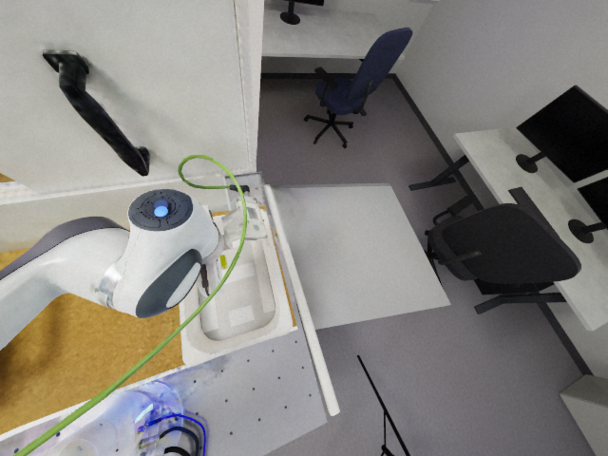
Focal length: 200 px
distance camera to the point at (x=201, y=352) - 51 centimetres
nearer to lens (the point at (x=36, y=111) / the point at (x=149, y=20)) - the point at (x=149, y=20)
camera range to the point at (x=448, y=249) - 154 centimetres
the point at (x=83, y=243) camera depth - 25 centimetres
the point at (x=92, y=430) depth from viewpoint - 48 centimetres
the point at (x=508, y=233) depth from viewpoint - 105 centimetres
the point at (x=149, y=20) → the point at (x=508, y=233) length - 155 centimetres
